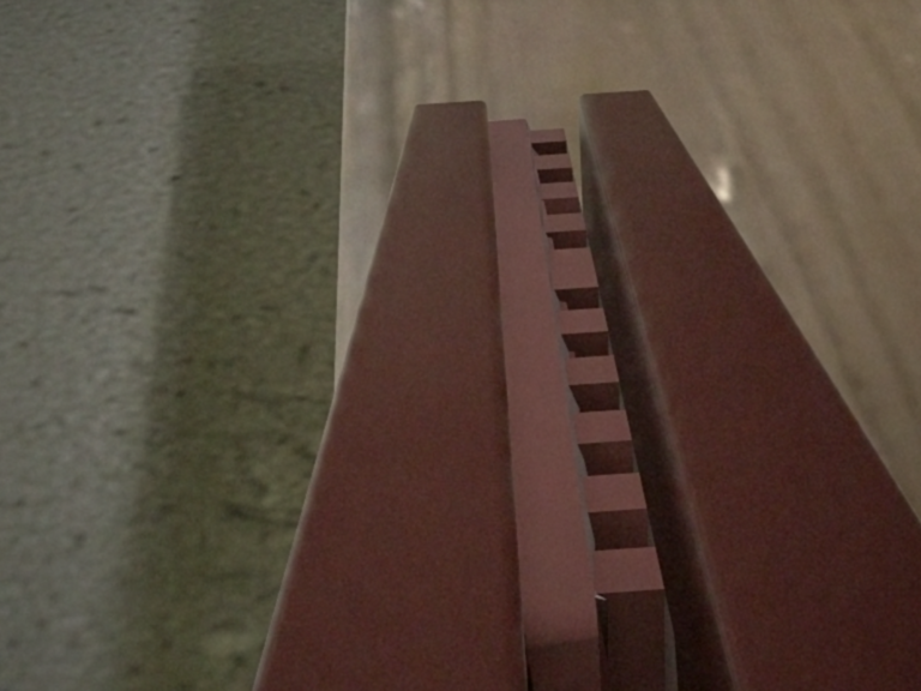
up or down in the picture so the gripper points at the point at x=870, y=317 down
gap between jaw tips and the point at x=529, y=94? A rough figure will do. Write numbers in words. seventeen centimetres
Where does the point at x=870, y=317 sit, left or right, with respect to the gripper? right
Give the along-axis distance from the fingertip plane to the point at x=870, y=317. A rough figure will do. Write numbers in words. eleven centimetres
